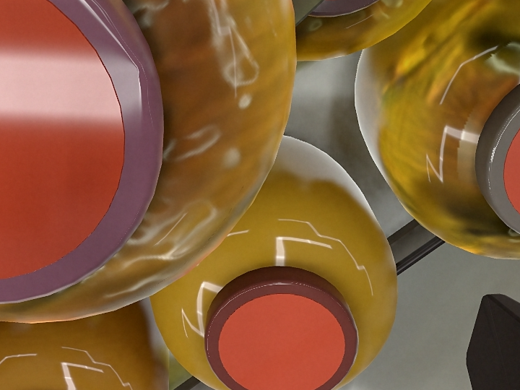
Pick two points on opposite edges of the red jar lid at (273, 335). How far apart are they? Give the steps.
Physical span ≈ 6.9 cm
Endpoints: (204, 335), (358, 335)
Span in pixels = 358 - 204 = 154 px
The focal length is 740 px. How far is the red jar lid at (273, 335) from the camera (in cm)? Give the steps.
Distance from the camera = focal length * physical span / span in pixels = 740 * 6.9 / 154 = 33.2 cm
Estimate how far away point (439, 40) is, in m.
0.31
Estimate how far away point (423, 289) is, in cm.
46.6
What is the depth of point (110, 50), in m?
0.12
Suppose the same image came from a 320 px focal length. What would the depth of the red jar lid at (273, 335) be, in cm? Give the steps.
Distance from the camera = focal length * physical span / span in pixels = 320 * 6.9 / 154 = 14.3 cm
